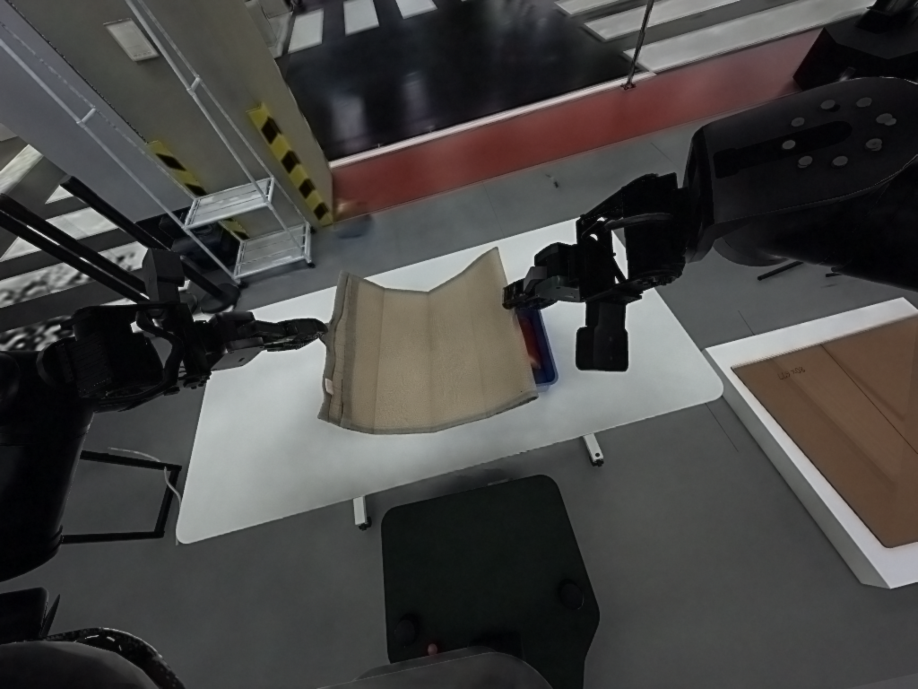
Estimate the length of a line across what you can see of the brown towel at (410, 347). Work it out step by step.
Real span ≈ 34.1 cm
Opposite edges: (325, 361), (521, 331)
Span in pixels = sqrt((521 - 325)^2 + (361 - 331)^2) = 198 px
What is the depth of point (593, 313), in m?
0.320
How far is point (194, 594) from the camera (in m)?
1.289
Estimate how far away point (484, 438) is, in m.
0.647
